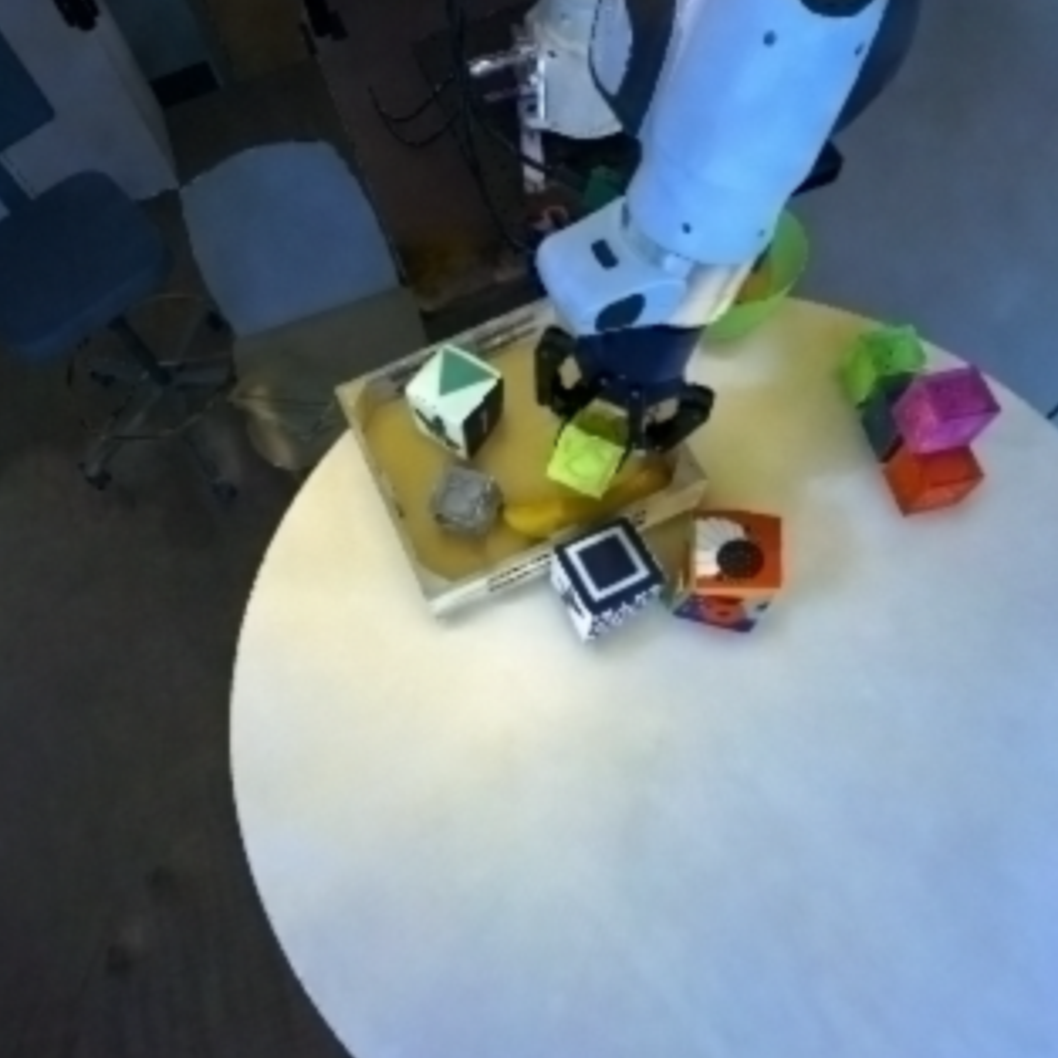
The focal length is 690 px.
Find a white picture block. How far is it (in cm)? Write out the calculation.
Location: (471, 407)
Opposite edges: (416, 372), (496, 425)
Apparent span = √((496 - 416)² + (425 - 372)²) = 96 px
True span ≈ 10.2 cm
Depth = focal length × true span / apparent span = 690 × 10.2 / 96 = 73.3 cm
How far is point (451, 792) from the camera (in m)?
0.66
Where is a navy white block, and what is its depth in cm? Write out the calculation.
Location: (593, 589)
Opposite edges: (561, 599), (652, 557)
Apparent span = √((652 - 561)² + (599 - 557)²) = 100 px
True span ≈ 9.0 cm
Depth = focal length × true span / apparent span = 690 × 9.0 / 100 = 62.1 cm
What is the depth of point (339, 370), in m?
1.63
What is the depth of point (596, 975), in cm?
58.9
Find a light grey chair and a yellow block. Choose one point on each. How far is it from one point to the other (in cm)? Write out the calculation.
Light grey chair: at (305, 251), depth ≈ 157.2 cm
Yellow block: at (576, 447), depth ≈ 58.3 cm
Offset across the image ≈ 81.7 cm
Depth offset = 157.2 - 58.3 = 98.9 cm
Straight-line distance = √(offset across the image² + depth offset²) = √(81.7² + 98.9²) = 128.3 cm
